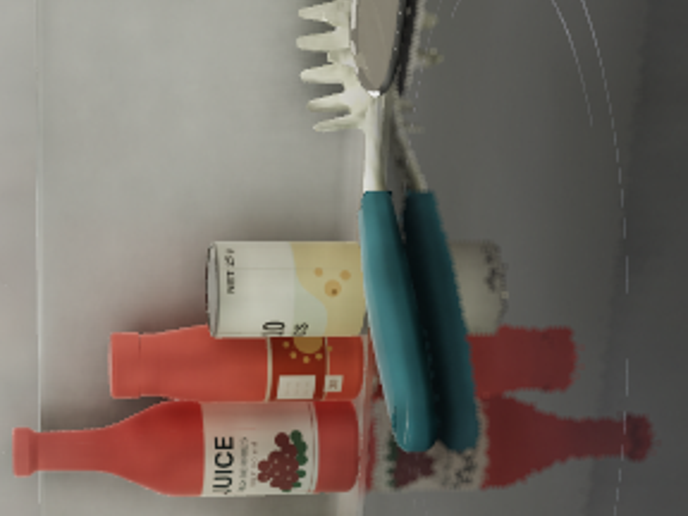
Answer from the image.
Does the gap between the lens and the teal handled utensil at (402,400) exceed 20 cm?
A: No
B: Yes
B
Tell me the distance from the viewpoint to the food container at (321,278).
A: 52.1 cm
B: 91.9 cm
A
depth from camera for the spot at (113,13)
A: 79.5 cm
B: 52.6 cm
B
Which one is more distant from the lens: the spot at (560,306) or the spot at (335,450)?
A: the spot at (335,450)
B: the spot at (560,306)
A
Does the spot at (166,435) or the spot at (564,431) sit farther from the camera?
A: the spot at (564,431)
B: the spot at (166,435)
B
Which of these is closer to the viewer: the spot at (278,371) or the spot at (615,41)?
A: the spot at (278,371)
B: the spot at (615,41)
B
